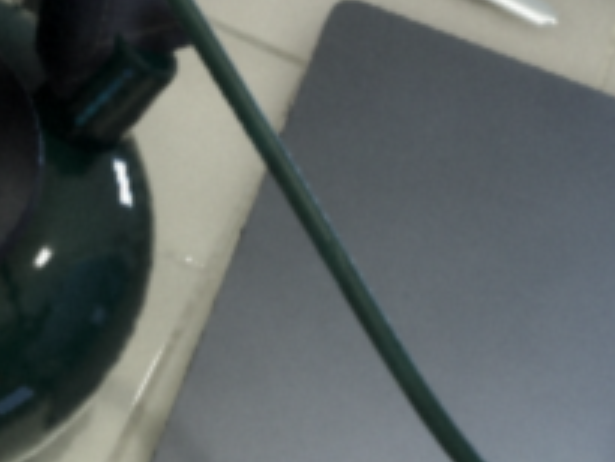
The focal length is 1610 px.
Measured point to point, the spot at pixel column 217, row 418 and the dark green kettle located at column 61, row 298 are 4 in apart.
The camera is separated from the dark green kettle located at column 61, row 298 by 19 in.
Along the camera's viewing axis, the spot at pixel column 217, row 418 is 22 in out.
The distance from the camera to the spot at pixel column 139, row 229 comes out to 20 in.
The direct distance between the spot at pixel column 370, row 406 and the spot at pixel column 97, row 184 works out to 5 in.
The distance between the lens and the spot at pixel column 460, row 355 is 23 in.
The spot at pixel column 370, row 406 appears at a camera distance of 22 in.
The spot at pixel column 52, row 412 appears at a camera distance of 19 in.
